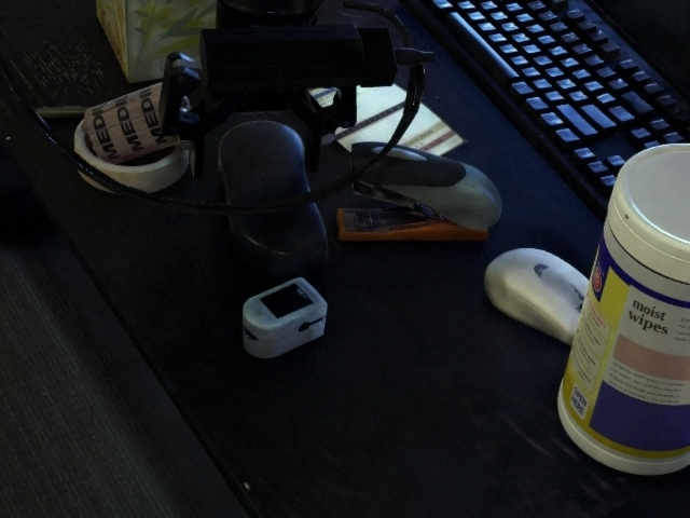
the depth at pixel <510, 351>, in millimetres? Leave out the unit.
1024
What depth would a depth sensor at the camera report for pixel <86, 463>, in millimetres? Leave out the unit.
1822
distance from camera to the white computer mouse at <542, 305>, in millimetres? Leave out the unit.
1025
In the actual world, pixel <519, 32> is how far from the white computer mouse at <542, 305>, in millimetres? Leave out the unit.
356
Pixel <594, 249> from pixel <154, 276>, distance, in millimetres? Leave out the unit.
354
